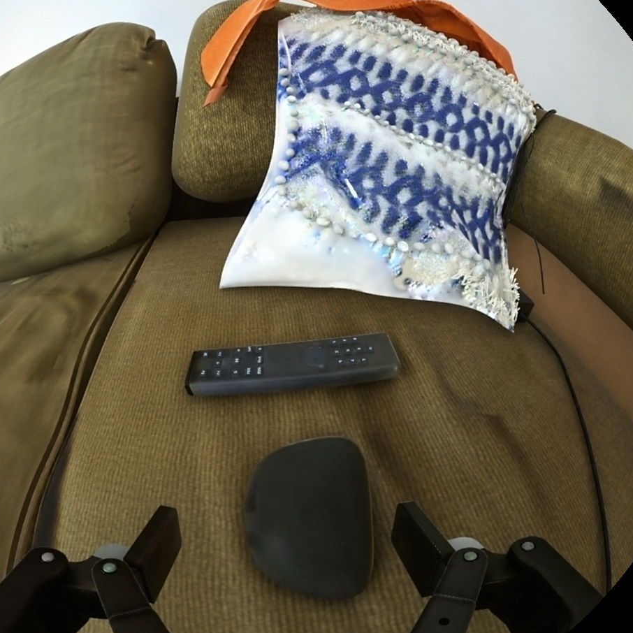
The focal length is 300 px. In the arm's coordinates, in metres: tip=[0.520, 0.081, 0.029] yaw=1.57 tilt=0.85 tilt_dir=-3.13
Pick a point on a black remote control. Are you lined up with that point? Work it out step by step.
Black remote control: at (282, 375)
Spot straight below the gripper: (287, 522)
Gap right in the image ~ -0.002 m
Gap up in the image ~ 0.120 m
Image right, in the arm's axes = (cos(yaw), sin(yaw)) = (cos(1.57), sin(1.57)) = (0.001, 1.000)
Image up, in the arm's axes = (-sin(yaw), cos(yaw)) = (-1.000, 0.001)
Move = gap right * image right + gap up * image up = -0.002 * (0.001, 1.000) + 0.120 * (-1.000, 0.001) = (-0.120, -0.002) m
New position = tip + move = (0.520, 0.081) + (-0.120, -0.002) = (0.400, 0.079) m
Distance to move = sqrt((-0.120)**2 + (-0.002)**2) = 0.120 m
Lined up (within 0.02 m)? 0.120 >= 0.02, so no
